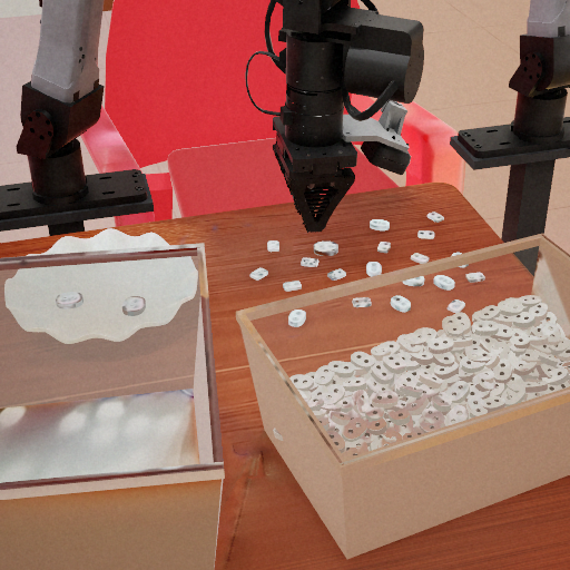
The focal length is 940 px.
distance from camera to pixel (46, 149)? A rough figure will do.
Answer:
Roughly 105 centimeters.
Pick the farther one: pixel (263, 138) or pixel (337, 483).
Answer:
Pixel (263, 138).
Quick check: how far is pixel (263, 138) from pixel (399, 143)? A rough figure will do.
Answer:
Roughly 73 centimeters.
depth of pixel (463, 147)
A rough figure will do.
Answer:
Roughly 123 centimeters.
Tell me how far into the scene pixel (435, 130) sits, measured from the camera. A rough figure will do.
Answer:
Roughly 133 centimeters.
What's the length of the vector from pixel (337, 483) to pixel (436, 362)? A rough figure will do.
Answer:
Roughly 20 centimeters.
